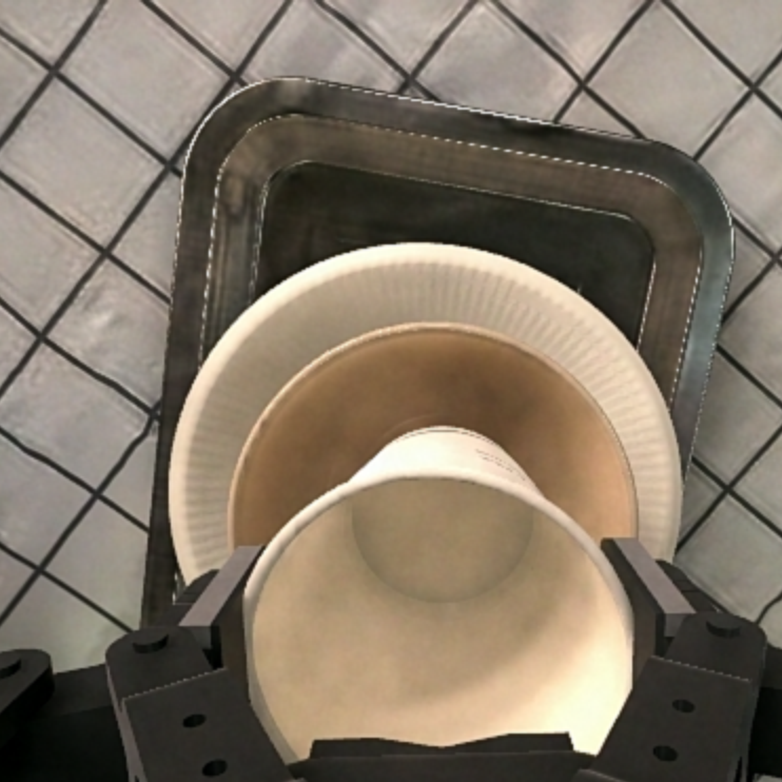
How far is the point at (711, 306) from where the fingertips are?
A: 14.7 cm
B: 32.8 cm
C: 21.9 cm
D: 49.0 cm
A
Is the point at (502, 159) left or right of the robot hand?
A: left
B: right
B
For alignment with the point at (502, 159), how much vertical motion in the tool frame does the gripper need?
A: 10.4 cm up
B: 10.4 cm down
A
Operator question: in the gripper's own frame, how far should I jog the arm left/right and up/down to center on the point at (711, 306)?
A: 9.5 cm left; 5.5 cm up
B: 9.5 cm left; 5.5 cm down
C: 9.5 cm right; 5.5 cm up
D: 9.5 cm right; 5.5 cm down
C
